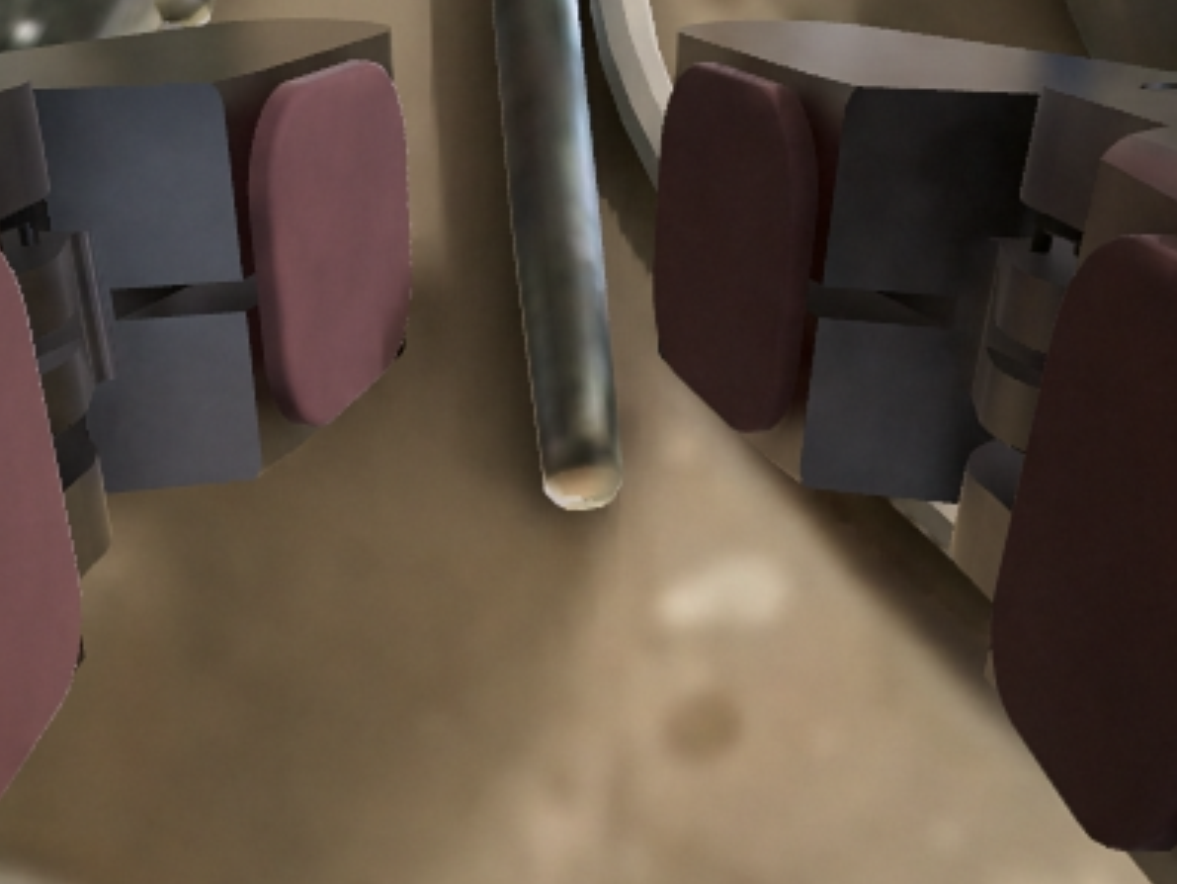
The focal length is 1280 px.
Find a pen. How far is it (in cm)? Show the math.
Position in the image: (549, 158)
Edge pixels: (510, 217), (598, 209)
Size in pixels = √((598 - 510)² + (217 - 209)²) = 88 px
Actual size ≈ 1.2 cm
Distance = focal length × actual size / size in pixels = 1280 × 1.2 / 88 = 17.5 cm
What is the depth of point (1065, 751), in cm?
7.2
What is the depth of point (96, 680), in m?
0.158
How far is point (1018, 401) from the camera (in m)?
0.093
